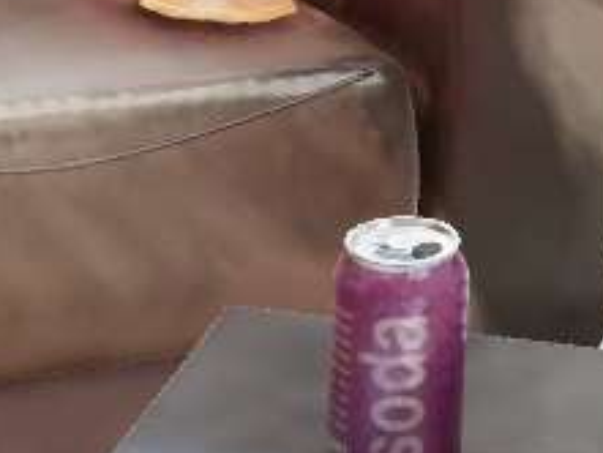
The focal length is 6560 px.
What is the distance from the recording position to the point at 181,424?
3085 millimetres

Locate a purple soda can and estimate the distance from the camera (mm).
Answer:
(402, 296), 2952 mm

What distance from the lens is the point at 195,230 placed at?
3.49 metres

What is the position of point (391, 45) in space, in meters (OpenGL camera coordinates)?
(0.049, 0.099, -3.578)

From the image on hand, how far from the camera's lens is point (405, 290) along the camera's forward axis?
295.2 cm

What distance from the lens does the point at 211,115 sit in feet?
11.42

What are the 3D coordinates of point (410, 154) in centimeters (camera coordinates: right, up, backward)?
(5.9, 3.9, -354.2)

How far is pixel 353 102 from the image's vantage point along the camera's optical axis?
3.52 m

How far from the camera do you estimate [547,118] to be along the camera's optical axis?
3565 millimetres

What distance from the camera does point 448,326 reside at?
296.7cm

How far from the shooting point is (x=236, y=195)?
11.473 feet
